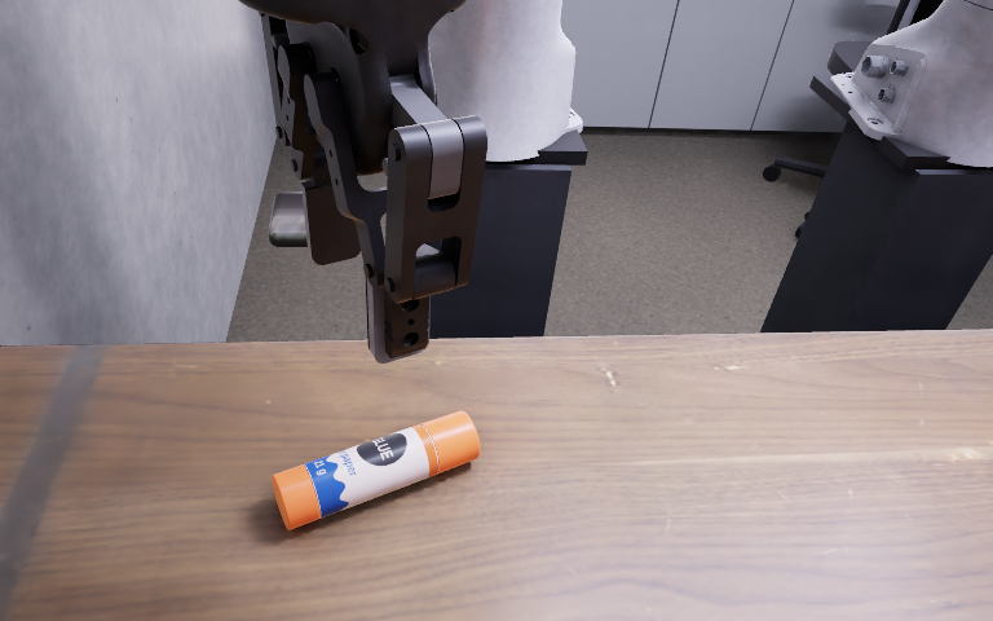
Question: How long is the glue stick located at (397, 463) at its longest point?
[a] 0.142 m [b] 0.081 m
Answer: [b] 0.081 m

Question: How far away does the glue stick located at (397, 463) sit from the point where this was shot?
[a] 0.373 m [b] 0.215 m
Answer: [a] 0.373 m

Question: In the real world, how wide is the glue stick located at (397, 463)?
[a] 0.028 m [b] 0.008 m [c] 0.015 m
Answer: [a] 0.028 m

